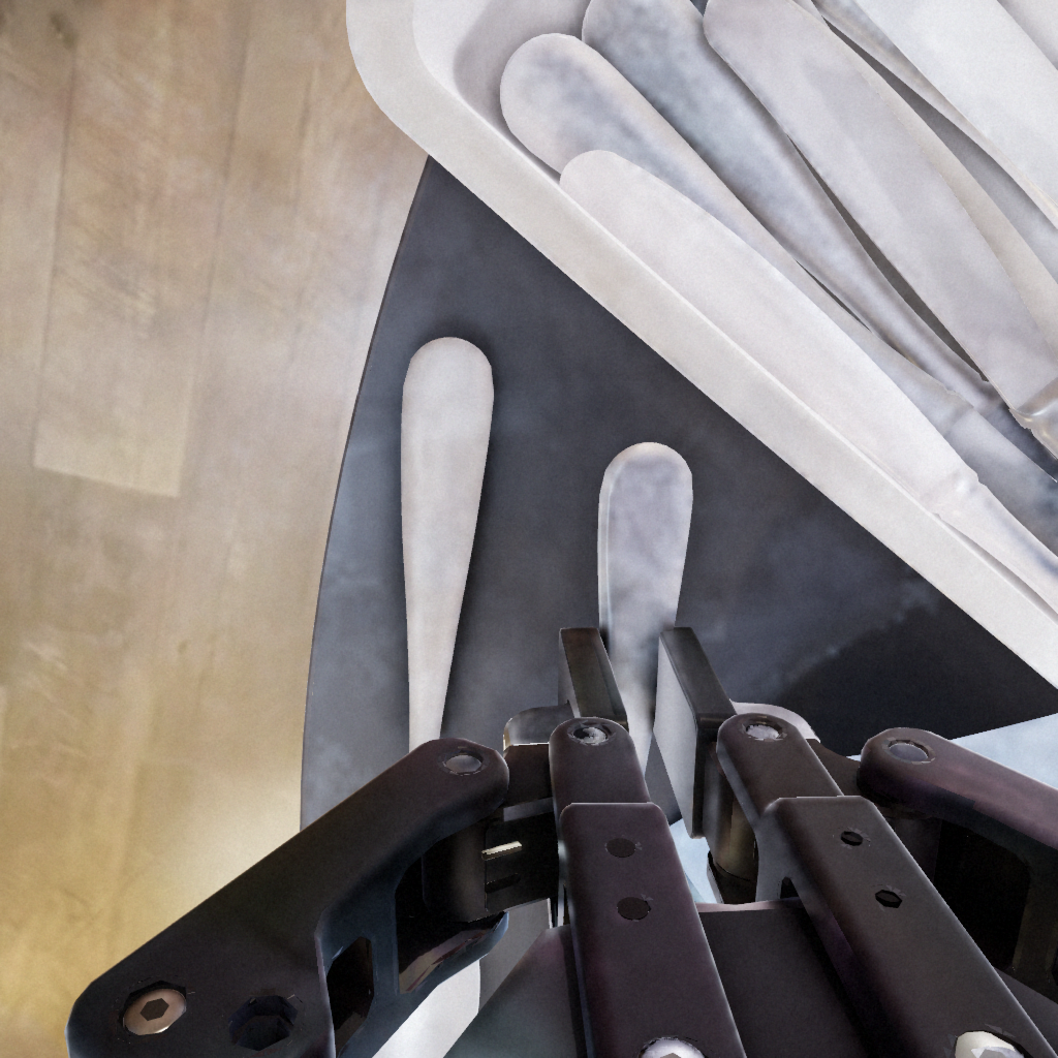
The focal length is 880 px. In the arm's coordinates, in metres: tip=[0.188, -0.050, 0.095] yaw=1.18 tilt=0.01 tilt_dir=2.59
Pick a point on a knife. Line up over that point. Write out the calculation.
Knife: at (862, 163)
Spot straight below the gripper: (597, 598)
Offset right in the picture ≈ 0.046 m
Offset up in the picture ≈ 0.095 m
Picture right, in the arm's axes = (cos(yaw), sin(yaw)) = (cos(1.18), sin(1.18)) = (0.381, 0.925)
Picture up, in the arm's axes = (-sin(yaw), cos(yaw)) = (-0.925, 0.381)
Move = offset right × picture right + offset up × picture up = 0.046 × (0.381, 0.925) + 0.095 × (-0.925, 0.381) = (-0.070, 0.079) m
New position = tip + move = (0.188, -0.050) + (-0.070, 0.079) = (0.118, 0.029) m
Length of the move = √((-0.070)² + 0.079²) = 0.106 m
Lined up before the move (within 0.02 m)? 0.106 ≥ 0.02, so no
